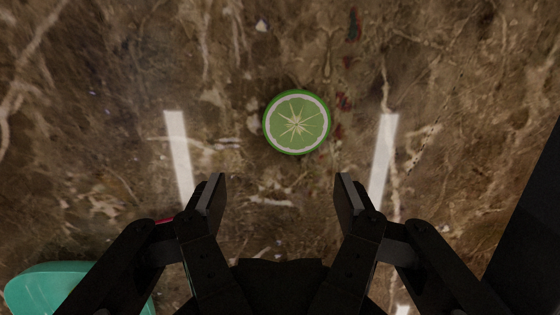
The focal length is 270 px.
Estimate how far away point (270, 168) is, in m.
0.22
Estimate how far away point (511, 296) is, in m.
0.57
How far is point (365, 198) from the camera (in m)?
0.14
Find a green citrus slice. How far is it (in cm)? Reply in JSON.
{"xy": [290, 125], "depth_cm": 19.8}
